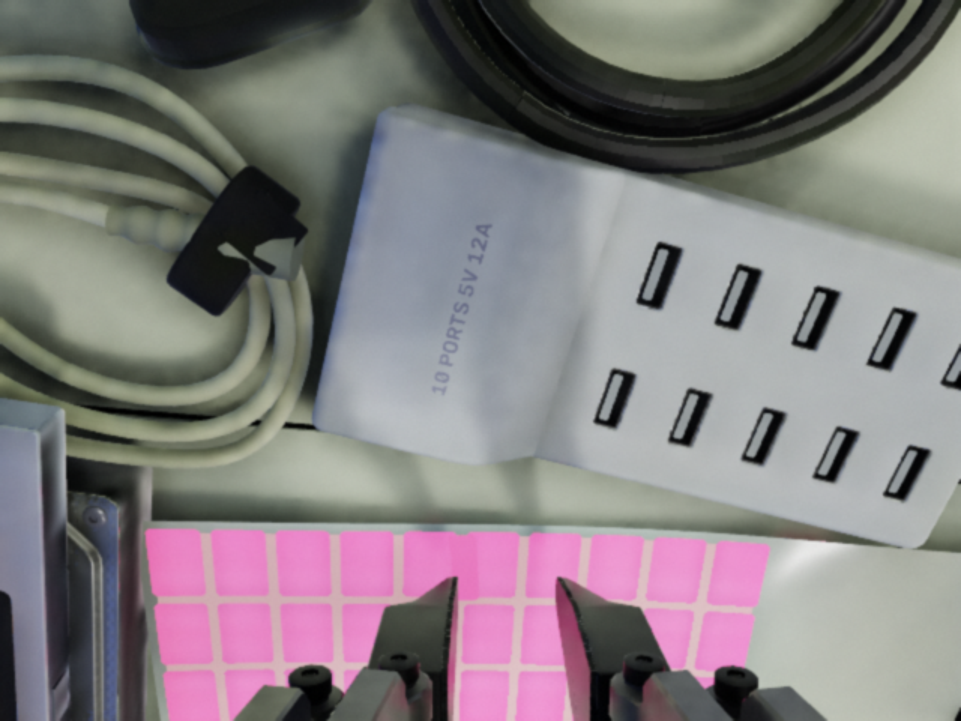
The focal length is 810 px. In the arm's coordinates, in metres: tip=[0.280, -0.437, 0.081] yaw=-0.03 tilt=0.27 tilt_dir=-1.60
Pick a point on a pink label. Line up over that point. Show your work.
Pink label: pixel (461, 552)
Spot straight below the gripper: (505, 563)
Gap right in the image: about -0.011 m
Gap up in the image: about 0.004 m
Image right, in the arm's axes = (cos(yaw), sin(yaw)) = (cos(-0.03), sin(-0.03)) = (1.000, -0.030)
Image up, in the arm's axes = (-sin(yaw), cos(yaw)) = (0.030, 1.000)
Move = gap right * image right + gap up * image up = -0.011 * (1.000, -0.030) + 0.004 * (0.030, 1.000) = (-0.011, 0.004) m
Goal = tip + move = (0.280, -0.437) + (-0.011, 0.004) = (0.269, -0.433) m
Length of the move = sqrt((-0.011)^2 + 0.004^2) = 0.012 m
Lined up to begin with (within 0.02 m)? 0.012 < 0.02, so yes
